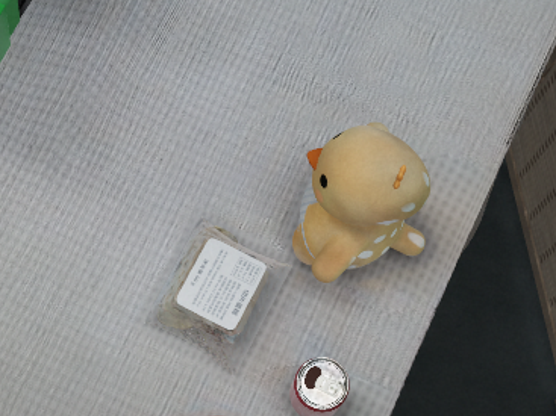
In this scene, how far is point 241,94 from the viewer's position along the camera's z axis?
135.2 cm

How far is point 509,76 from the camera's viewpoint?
1368 mm

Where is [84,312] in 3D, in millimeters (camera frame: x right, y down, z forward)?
(-194, 105, 1282)

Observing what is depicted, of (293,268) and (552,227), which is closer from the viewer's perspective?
(293,268)

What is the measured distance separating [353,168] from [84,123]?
13.41 inches

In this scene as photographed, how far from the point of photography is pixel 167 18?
54.04 inches

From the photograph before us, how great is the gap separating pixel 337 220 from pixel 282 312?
5.20 inches

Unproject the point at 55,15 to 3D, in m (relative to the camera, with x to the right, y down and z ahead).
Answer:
(-0.237, -0.204, 1.367)

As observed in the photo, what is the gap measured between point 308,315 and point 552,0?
17.19 inches

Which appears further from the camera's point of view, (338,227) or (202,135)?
(202,135)

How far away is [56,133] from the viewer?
1332mm

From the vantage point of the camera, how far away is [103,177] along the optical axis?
1321 mm

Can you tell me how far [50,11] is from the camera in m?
1.369

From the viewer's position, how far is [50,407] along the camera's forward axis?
4.116 feet

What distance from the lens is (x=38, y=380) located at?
1262mm

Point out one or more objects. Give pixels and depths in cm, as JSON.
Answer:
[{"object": "red drink can", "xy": [331, 384], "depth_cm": 118.6}, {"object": "clear bag", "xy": [218, 289], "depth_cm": 124.6}, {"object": "yellow plush toy", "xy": [358, 198], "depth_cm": 113.7}]

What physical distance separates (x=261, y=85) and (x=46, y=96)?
225 mm

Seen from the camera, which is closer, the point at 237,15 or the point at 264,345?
the point at 264,345
